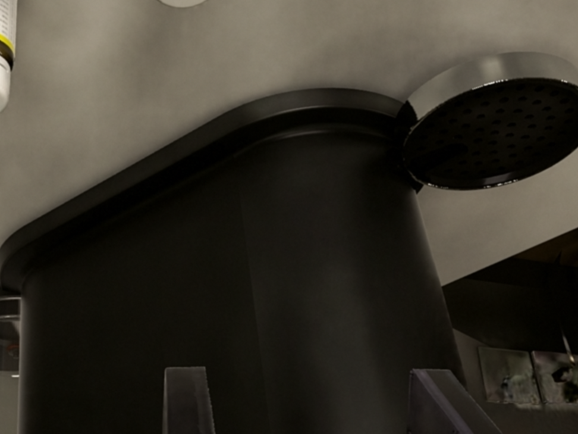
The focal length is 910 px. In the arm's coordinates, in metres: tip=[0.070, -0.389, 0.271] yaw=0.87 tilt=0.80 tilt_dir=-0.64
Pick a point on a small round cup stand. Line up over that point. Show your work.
Small round cup stand: at (456, 128)
Where the gripper would land: above the picture
Gap right in the picture ≈ 0.125 m
Gap up in the picture ≈ -0.165 m
Picture right, in the arm's axes = (cos(yaw), sin(yaw)) = (cos(0.87), sin(0.87)) = (0.645, 0.764)
Picture up, in the arm's axes = (-sin(yaw), cos(yaw)) = (-0.764, 0.645)
Move = gap right · picture right + gap up · picture up = 0.125 · (0.645, 0.764) + (-0.165) · (-0.764, 0.645) = (0.207, -0.011) m
Goal = tip + move = (0.070, -0.389) + (0.207, -0.011) = (0.277, -0.400) m
Length of the move = √(0.207² + (-0.011)²) = 0.207 m
Lined up before moving (within 0.02 m)? 0.207 ≥ 0.02, so no
